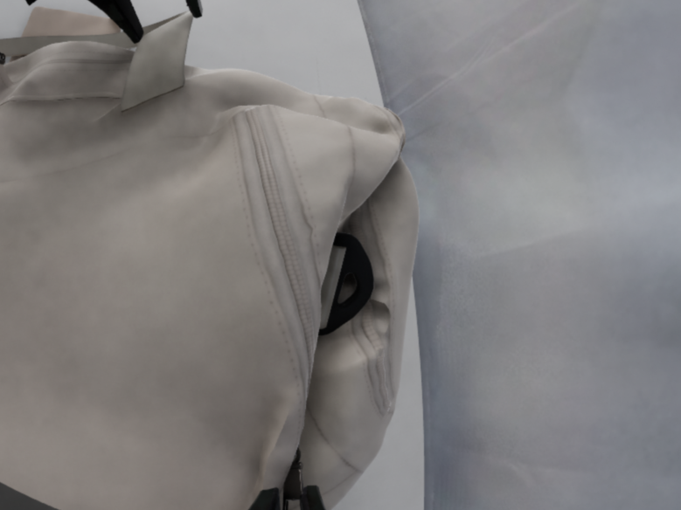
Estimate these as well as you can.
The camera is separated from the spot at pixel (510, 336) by 32.4 cm.
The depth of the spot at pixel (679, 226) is 18.0 cm.
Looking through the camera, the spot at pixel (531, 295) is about 30.3 cm away.
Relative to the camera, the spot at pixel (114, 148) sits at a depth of 14.3 cm.
